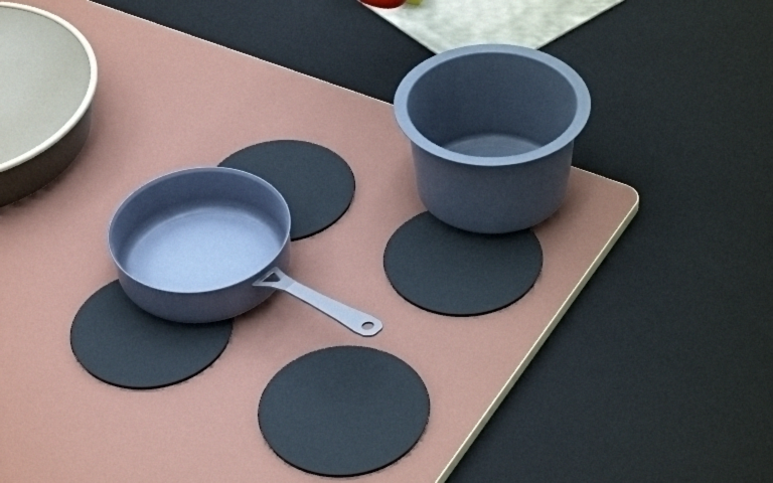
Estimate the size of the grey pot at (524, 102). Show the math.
Actual span ≈ 13.4 cm
Edge pixels: (492, 44), (492, 233)
Span in pixels = 233 - 44 = 189 px
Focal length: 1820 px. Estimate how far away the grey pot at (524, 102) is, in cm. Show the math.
Depth = focal length · actual span / span in pixels = 1820 · 13.4 / 189 = 129.0 cm
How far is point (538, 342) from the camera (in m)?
1.146
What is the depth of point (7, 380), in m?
1.140
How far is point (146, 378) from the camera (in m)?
1.132
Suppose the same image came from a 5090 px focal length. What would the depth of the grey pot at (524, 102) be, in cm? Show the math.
Depth = focal length · actual span / span in pixels = 5090 · 13.4 / 189 = 360.9 cm
